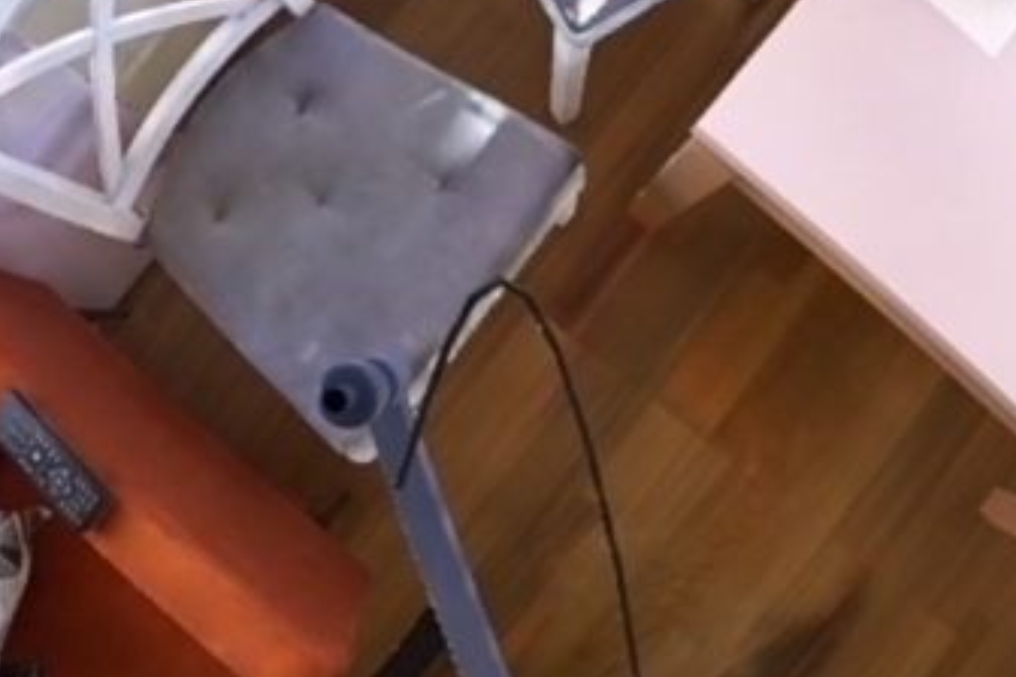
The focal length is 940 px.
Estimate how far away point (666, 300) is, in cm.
154.6
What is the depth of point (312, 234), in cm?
102.9
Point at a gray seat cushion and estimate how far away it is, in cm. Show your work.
Location: (285, 255)
Opposite edges: (232, 342), (439, 69)
Size in the image = √((439 − 232)² + (342 − 69)²) = 343 px
Physical size ≈ 39.0 cm
Distance from the camera = focal length × physical size ÷ size in the image = 940 × 39.0 ÷ 343 = 106.9 cm
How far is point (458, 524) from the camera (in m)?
1.526
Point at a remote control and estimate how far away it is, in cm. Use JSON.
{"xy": [80, 509], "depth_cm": 81.4}
